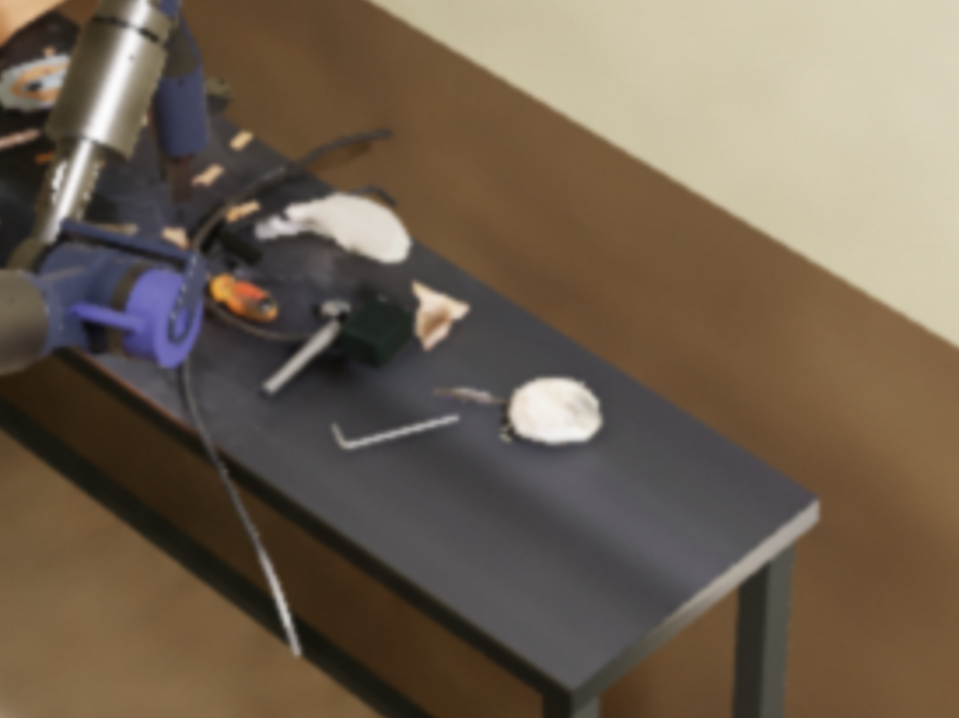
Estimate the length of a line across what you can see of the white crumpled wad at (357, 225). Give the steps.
Physical span ≈ 9.7 cm
Opposite edges: (313, 203), (405, 249)
Apparent span = √((405 - 313)² + (249 - 203)²) = 103 px
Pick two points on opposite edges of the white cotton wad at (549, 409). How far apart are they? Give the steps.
Physical span ≈ 7.9 cm
Opposite edges: (508, 409), (598, 409)
Apparent span = 598 - 508 = 90 px
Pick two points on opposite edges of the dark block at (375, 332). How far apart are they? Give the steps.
Physical span ≈ 6.2 cm
Opposite edges: (352, 356), (400, 308)
Apparent span = √((400 - 352)² + (356 - 308)²) = 68 px
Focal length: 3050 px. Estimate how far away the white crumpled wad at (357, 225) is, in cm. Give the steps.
Depth = focal length × physical span / apparent span = 3050 × 9.7 / 103 = 287.2 cm
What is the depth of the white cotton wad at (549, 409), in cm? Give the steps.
Depth = focal length × physical span / apparent span = 3050 × 7.9 / 90 = 267.7 cm
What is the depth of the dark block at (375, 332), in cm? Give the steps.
Depth = focal length × physical span / apparent span = 3050 × 6.2 / 68 = 278.1 cm
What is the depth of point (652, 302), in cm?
281.5
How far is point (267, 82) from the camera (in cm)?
309.0
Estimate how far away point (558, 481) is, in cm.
264.5
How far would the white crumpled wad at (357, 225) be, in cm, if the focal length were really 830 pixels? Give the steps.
Depth = focal length × physical span / apparent span = 830 × 9.7 / 103 = 78.2 cm
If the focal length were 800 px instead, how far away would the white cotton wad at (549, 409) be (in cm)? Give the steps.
Depth = focal length × physical span / apparent span = 800 × 7.9 / 90 = 70.2 cm
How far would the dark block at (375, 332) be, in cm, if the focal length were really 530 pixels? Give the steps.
Depth = focal length × physical span / apparent span = 530 × 6.2 / 68 = 48.3 cm
